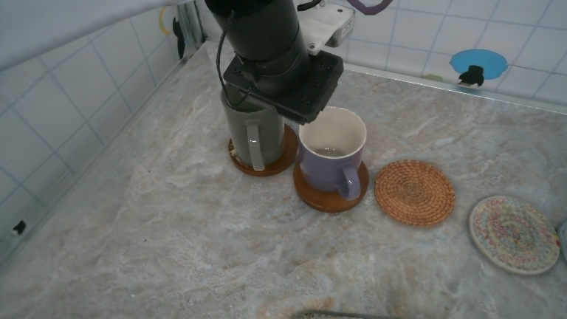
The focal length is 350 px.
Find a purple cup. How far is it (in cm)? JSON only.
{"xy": [331, 131], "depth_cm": 49.9}
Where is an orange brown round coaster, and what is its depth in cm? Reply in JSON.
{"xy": [404, 198], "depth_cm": 48.2}
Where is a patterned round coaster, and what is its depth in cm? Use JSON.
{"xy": [499, 235], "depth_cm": 44.1}
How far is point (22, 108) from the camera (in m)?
0.477
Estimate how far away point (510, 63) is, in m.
0.592
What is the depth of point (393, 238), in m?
0.453
